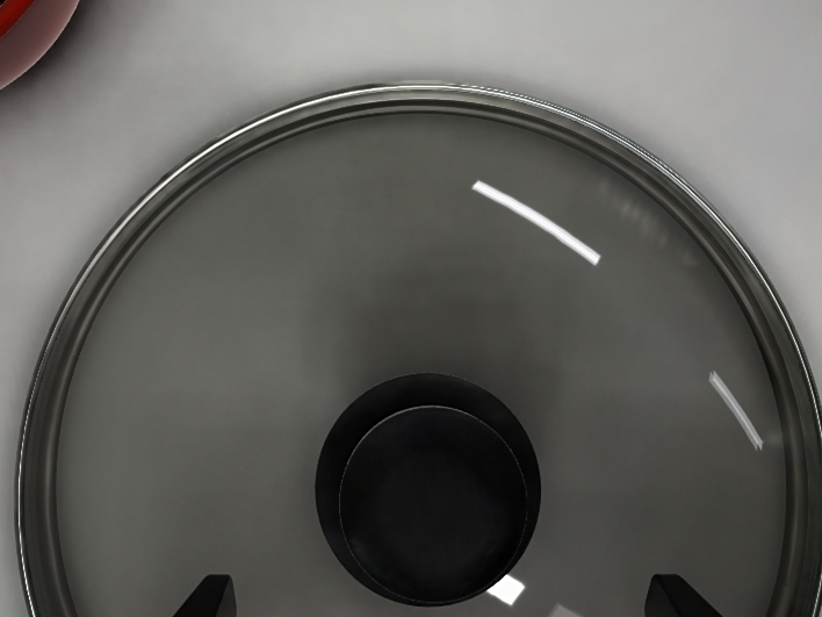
Quick sanity check: is the surface at 454,380 closer than 0.05 metres to the end effector tips?
Answer: No.
